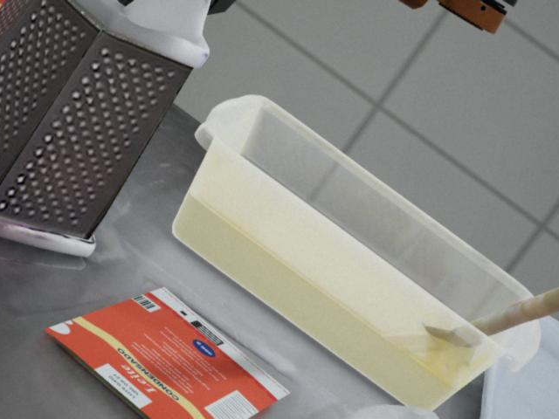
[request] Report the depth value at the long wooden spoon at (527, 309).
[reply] 1.006 meters
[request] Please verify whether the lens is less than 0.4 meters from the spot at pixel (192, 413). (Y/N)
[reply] N
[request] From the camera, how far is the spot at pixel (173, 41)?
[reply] 0.978 meters
